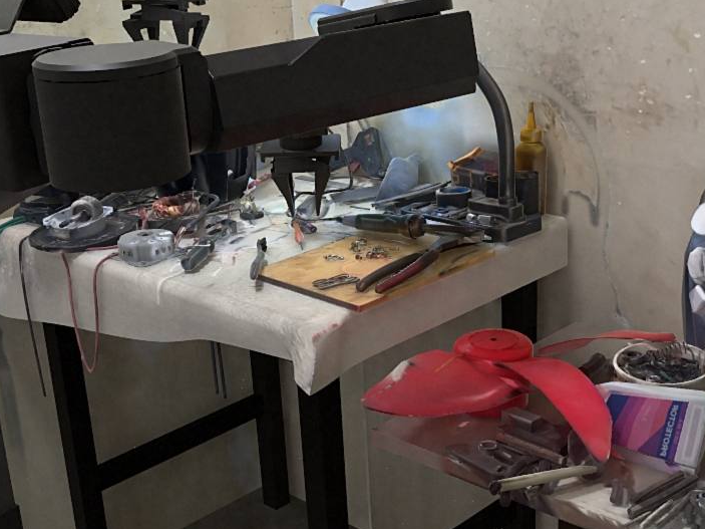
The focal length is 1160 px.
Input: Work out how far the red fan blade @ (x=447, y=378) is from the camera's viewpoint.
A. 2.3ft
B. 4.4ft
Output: B.
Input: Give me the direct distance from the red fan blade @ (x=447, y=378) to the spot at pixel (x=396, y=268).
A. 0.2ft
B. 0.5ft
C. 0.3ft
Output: B.
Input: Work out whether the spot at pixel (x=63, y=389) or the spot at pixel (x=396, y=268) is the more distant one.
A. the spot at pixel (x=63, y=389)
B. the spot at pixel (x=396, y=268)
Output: A.
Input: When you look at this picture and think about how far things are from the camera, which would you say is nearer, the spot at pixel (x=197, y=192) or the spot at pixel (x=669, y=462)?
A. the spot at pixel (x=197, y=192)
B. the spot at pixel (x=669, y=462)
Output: B.
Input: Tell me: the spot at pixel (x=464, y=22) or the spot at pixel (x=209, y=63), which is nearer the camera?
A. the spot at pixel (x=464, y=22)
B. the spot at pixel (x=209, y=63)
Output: B.
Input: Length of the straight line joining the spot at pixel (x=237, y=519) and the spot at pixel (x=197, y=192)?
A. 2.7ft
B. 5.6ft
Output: A.
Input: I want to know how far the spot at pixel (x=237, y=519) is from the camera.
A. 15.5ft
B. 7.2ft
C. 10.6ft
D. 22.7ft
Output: B.
